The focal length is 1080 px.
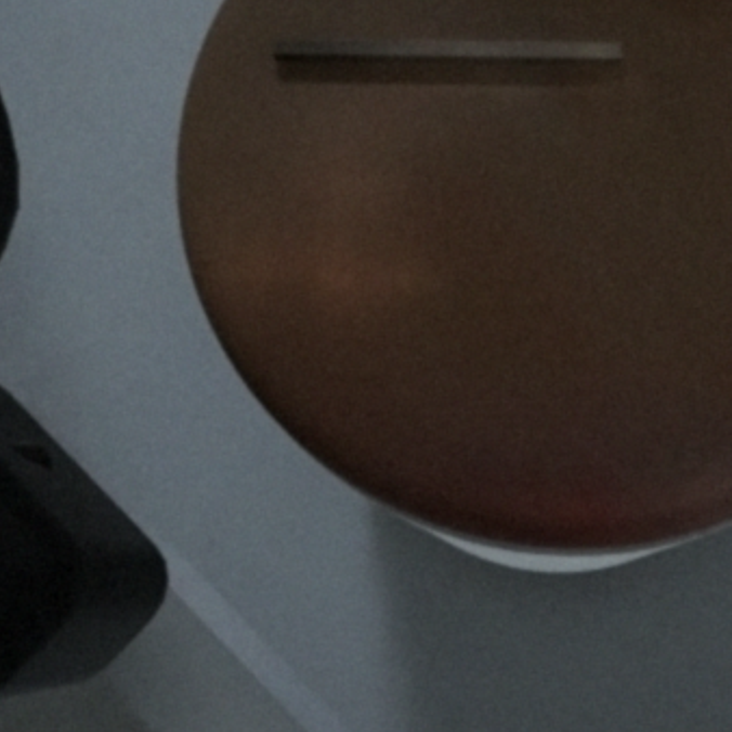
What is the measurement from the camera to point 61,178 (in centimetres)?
27.5

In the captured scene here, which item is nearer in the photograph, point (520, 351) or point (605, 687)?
point (520, 351)

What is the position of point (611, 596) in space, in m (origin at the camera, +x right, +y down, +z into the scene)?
(0.053, 0.049, 0.236)

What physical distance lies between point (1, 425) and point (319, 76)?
57 mm

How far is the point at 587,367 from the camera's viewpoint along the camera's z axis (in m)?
0.118

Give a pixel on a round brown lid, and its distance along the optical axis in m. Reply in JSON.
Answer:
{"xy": [726, 154], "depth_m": 0.121}

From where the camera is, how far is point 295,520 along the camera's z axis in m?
0.250

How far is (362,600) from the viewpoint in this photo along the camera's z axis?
0.801ft

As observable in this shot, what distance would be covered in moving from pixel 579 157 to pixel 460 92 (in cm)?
1.7

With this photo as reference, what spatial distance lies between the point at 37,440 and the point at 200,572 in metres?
0.107

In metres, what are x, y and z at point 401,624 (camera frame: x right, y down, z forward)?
(0.009, 0.054, 0.242)

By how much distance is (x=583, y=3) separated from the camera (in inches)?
5.00

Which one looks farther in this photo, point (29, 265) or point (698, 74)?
point (29, 265)

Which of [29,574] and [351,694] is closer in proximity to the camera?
[29,574]

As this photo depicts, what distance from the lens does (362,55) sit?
12.8cm

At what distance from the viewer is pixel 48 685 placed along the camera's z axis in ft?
0.453

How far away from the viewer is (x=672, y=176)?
0.121 meters
